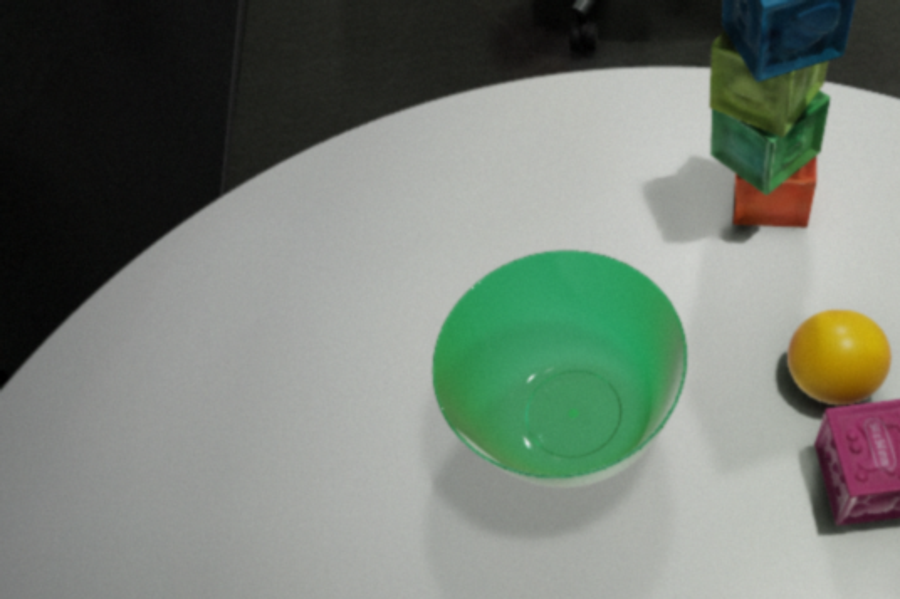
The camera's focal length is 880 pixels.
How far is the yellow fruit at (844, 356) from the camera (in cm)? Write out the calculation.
Physical span ≈ 6.1 cm
Edges: (787, 356), (891, 356)
Apparent span = 891 − 787 = 104 px
Distance = focal length × physical span / apparent span = 880 × 6.1 / 104 = 51.6 cm
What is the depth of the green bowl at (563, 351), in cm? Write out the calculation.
Physical span ≈ 15.0 cm
Edges: (457, 302), (664, 427)
Apparent span = √((664 − 457)² + (427 − 302)²) = 242 px
Distance = focal length × physical span / apparent span = 880 × 15.0 / 242 = 54.5 cm
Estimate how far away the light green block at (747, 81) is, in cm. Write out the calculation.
Physical span ≈ 6.9 cm
Edges: (710, 71), (810, 100)
Apparent span = √((810 − 710)² + (100 − 71)²) = 104 px
Distance = focal length × physical span / apparent span = 880 × 6.9 / 104 = 58.4 cm
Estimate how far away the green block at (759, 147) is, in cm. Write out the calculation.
Physical span ≈ 7.3 cm
Edges: (713, 156), (822, 137)
Apparent span = √((822 − 713)² + (156 − 137)²) = 111 px
Distance = focal length × physical span / apparent span = 880 × 7.3 / 111 = 57.9 cm
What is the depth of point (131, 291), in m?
0.701
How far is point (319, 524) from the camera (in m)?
0.574
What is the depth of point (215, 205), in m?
0.737
